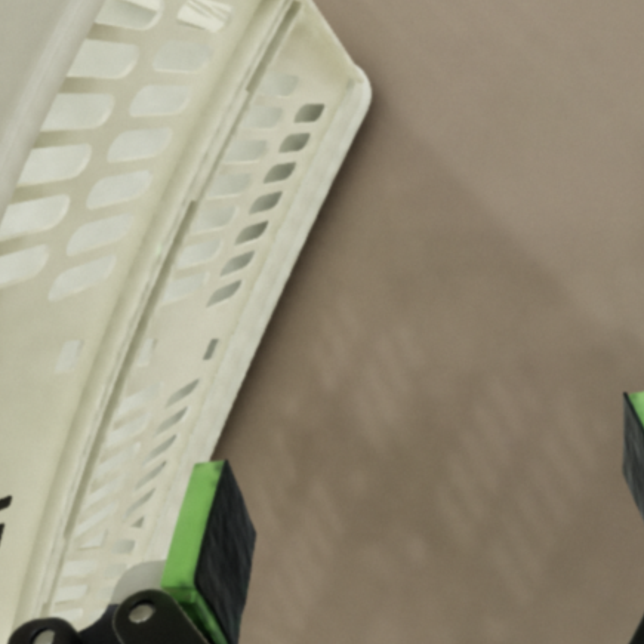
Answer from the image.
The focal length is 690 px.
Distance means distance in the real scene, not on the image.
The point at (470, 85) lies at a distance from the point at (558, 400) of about 5 inches.
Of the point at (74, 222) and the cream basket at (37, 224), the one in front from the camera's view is the point at (74, 222).
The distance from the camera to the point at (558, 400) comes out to 9 inches.
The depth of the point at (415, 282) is 10 inches.
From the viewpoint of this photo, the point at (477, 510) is 10 inches away.
